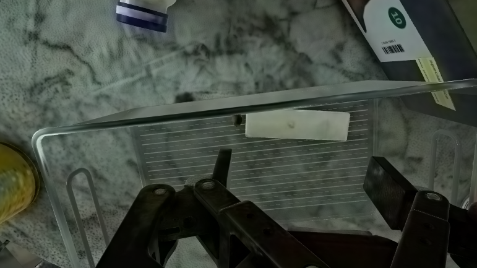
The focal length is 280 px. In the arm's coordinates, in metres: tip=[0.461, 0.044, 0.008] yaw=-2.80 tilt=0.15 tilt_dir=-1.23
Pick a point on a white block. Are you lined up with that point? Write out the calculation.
White block: at (284, 128)
Where the gripper would land: (278, 128)
Error right in the image: about 0.005 m
Error up in the image: about 0.000 m
Image right, in the arm's axes = (cos(yaw), sin(yaw)) = (cos(-2.80), sin(-2.80)) = (-0.942, -0.335)
Image up, in the arm's axes = (-sin(yaw), cos(yaw)) = (0.335, -0.942)
Move = error right * image right + error up * image up = 0.005 * (-0.942, -0.335) + 0.000 * (0.335, -0.942) = (-0.005, -0.002) m
Goal = tip + move = (0.461, 0.044) + (-0.005, -0.002) = (0.456, 0.042) m
Length of the move = sqrt((-0.005)^2 + (-0.002)^2) = 0.005 m
Lined up (within 0.02 m)? 0.005 < 0.02, so yes
